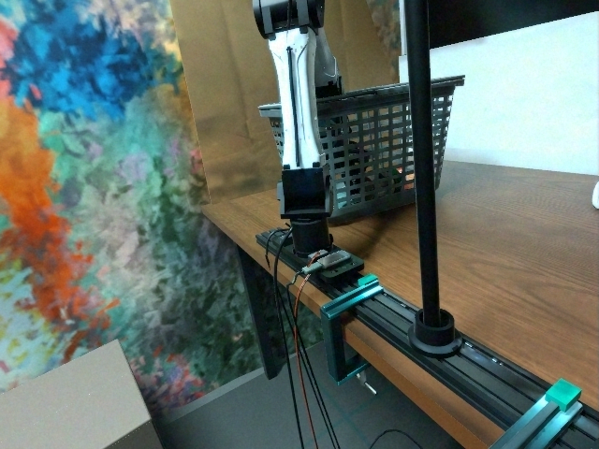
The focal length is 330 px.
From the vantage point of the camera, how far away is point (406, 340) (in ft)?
1.235

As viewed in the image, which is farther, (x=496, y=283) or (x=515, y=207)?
(x=515, y=207)

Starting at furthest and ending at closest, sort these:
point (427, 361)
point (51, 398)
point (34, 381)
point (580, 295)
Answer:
point (34, 381), point (51, 398), point (580, 295), point (427, 361)

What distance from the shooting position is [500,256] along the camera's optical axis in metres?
0.545

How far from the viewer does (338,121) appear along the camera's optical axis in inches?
28.97

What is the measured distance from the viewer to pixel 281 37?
0.472 metres

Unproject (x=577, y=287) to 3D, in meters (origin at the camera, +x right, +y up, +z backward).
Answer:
(0.374, -0.085, -0.446)

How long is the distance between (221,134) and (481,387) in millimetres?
953

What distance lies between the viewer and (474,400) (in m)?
0.310

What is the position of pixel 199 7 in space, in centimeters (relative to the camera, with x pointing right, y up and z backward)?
(-28.2, 61.4, -93.8)

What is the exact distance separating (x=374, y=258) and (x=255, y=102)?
2.327ft

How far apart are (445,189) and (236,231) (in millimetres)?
570

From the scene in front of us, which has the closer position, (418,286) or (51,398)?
(418,286)

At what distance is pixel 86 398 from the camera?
0.814m

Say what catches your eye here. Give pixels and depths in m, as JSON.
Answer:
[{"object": "gray plastic basket", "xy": [357, 210], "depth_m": 0.757}]

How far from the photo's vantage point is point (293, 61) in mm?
476

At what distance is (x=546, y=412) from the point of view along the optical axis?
0.859 feet

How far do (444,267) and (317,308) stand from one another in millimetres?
220
